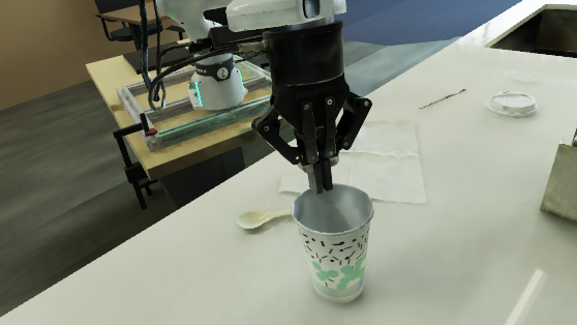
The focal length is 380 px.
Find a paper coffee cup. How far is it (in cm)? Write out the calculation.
Location: (331, 212)
Opposite edges: (305, 252), (368, 232)
Span in the image = sqrt((368 - 305)^2 + (252 - 232)^2) = 66 px
Physical span: about 7.5 cm
Distance from the camera = focal length * physical span / span in the image = 380 * 7.5 / 66 = 43.2 cm
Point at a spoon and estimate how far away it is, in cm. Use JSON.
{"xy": [247, 223], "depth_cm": 58.0}
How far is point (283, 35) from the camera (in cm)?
33.7
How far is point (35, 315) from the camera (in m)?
0.488
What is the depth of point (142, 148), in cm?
109.6
